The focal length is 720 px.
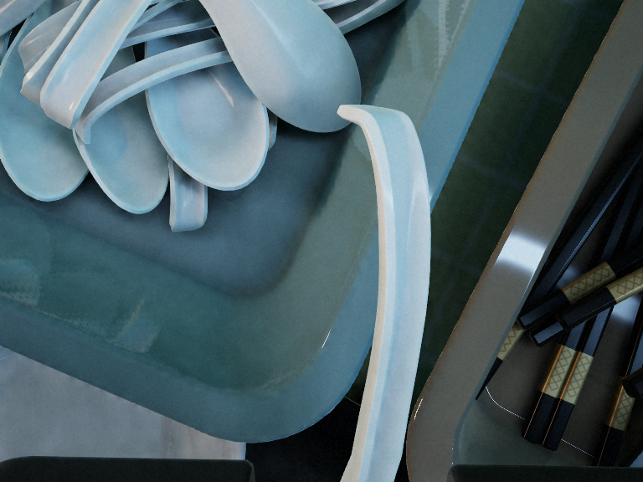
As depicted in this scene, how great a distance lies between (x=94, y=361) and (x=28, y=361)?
9.8 cm

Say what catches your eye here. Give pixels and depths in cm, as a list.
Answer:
- chopstick [633, 151]: 27.7 cm
- white spoon [403, 236]: 13.4 cm

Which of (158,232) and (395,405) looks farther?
(158,232)

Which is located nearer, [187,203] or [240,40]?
[240,40]

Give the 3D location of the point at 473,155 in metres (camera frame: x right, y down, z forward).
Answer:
(0.062, -0.035, 0.292)

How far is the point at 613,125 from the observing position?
0.658ft

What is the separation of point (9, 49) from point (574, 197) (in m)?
0.206

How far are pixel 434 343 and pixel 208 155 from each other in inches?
4.59

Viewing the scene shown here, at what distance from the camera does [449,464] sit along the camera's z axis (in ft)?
0.642

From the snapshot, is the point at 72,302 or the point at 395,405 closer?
the point at 395,405

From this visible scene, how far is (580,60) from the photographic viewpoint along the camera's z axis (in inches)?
11.58

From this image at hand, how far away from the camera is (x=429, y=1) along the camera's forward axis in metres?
0.248

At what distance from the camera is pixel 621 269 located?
26.8 cm

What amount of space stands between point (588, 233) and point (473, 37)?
4.37 inches

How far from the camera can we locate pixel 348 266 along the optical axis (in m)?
0.205

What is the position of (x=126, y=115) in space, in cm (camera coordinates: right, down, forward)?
(-7.7, -5.0, 28.4)

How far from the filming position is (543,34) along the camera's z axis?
0.294 m

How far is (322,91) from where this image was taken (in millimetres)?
255
